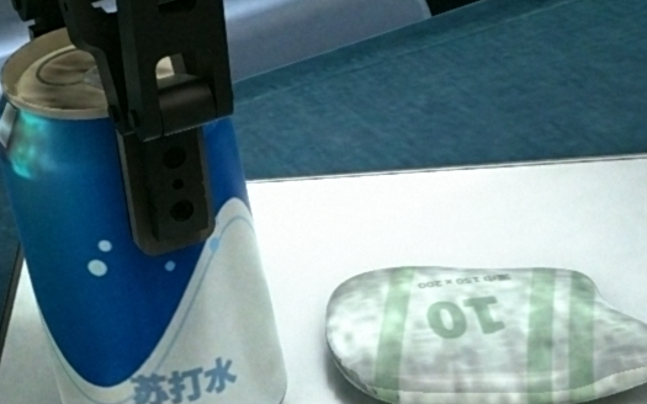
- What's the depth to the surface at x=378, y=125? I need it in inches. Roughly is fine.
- 40 in
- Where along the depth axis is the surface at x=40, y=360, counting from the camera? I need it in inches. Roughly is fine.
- 36 in
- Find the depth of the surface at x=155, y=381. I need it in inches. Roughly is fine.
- 32 in
